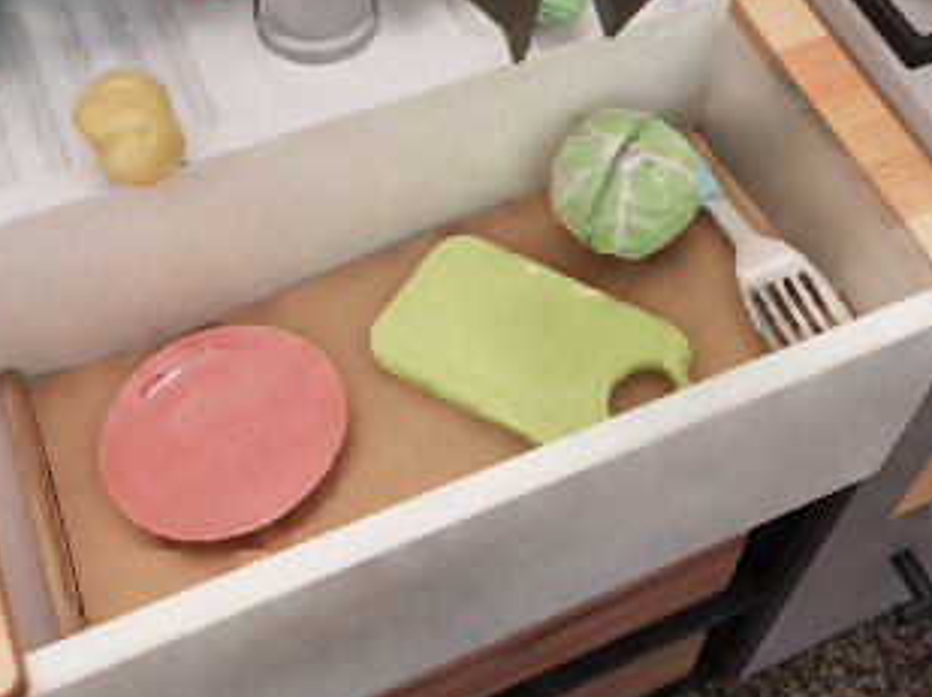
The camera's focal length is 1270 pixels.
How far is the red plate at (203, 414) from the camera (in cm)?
49.5
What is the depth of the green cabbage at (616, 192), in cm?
51.2
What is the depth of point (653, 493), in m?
0.459
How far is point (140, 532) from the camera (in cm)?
47.6
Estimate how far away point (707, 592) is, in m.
0.721
